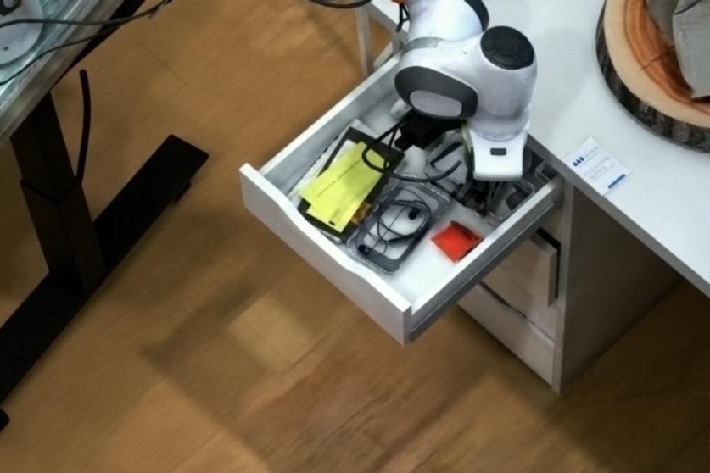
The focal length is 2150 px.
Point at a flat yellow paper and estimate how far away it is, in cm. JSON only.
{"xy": [350, 175], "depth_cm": 306.2}
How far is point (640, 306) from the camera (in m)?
3.561
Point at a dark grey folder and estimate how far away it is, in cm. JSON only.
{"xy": [348, 138], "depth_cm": 309.9}
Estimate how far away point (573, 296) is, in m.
3.277
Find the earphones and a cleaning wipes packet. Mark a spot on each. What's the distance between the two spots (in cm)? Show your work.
Earphones: pixel (414, 213), depth ≈ 303.3 cm
Cleaning wipes packet: pixel (592, 165), depth ≈ 289.7 cm
Offset in the image plane ≈ 24.0 cm
Depth offset = 303.3 − 289.7 = 13.6 cm
Straight-line distance = √(offset in the image plane² + depth offset²) = √(24.0² + 13.6²) = 27.6 cm
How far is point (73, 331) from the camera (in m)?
3.680
